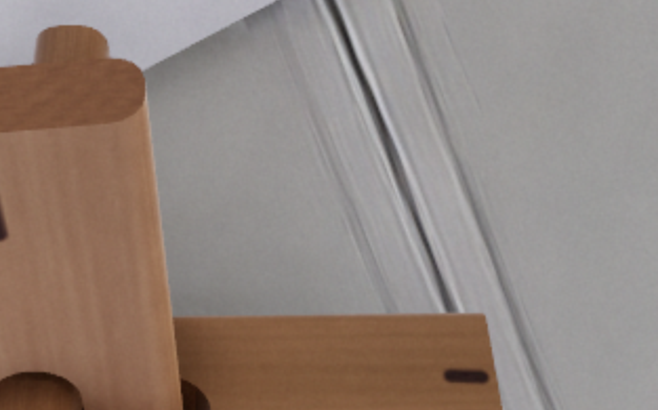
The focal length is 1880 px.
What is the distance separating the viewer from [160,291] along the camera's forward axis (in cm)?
17.2

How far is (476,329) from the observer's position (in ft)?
0.652

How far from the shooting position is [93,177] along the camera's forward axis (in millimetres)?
159

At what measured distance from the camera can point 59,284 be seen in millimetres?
168

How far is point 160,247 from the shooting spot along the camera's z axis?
169mm
